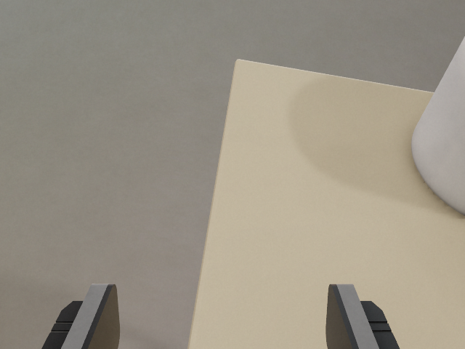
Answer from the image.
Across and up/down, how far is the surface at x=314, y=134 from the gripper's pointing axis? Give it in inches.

2.5 in to the right; 0.6 in down

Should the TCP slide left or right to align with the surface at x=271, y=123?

right

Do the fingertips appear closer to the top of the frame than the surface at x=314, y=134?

no

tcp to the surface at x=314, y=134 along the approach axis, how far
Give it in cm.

25.4 cm

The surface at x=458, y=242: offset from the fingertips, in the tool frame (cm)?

15.2 cm to the right; 7.0 cm down; 18.3 cm forward

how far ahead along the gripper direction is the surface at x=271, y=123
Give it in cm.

25.9 cm

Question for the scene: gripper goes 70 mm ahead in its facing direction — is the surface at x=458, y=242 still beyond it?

yes

